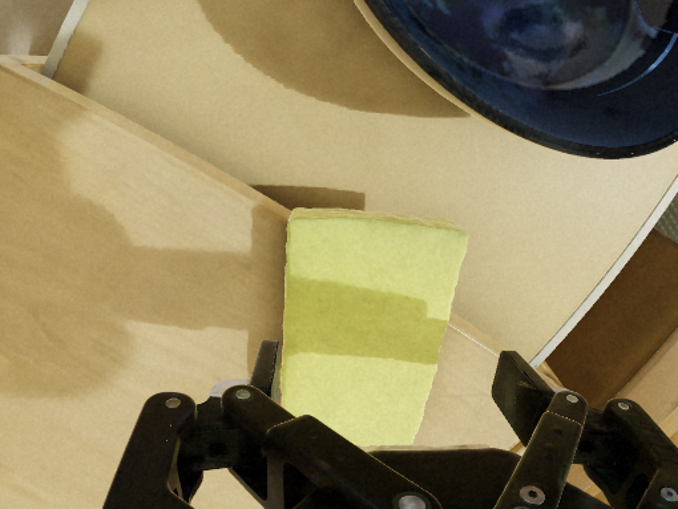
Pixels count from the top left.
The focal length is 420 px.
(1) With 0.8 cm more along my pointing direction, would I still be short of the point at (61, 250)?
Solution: Yep.
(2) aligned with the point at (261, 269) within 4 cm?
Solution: Nope.
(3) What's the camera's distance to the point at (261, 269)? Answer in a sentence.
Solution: It's about 18.1 cm away.
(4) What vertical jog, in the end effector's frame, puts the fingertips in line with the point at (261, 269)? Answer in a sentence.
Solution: Move 3.0 cm up.
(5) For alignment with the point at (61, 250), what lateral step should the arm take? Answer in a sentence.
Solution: It comes to 15.2 cm left.
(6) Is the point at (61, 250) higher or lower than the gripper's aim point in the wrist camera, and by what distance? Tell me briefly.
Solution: About 4.3 cm up.
